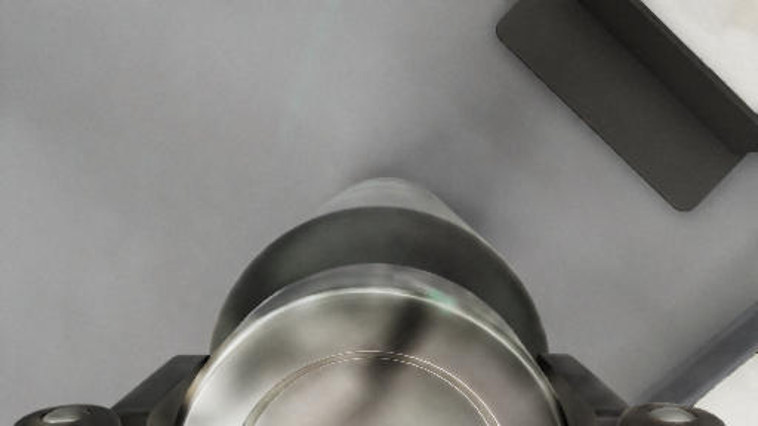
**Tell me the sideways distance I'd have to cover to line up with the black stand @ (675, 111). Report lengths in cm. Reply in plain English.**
Close to 14.4cm to the right.

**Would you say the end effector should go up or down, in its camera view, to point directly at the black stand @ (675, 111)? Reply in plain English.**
Up, in the camera frame.

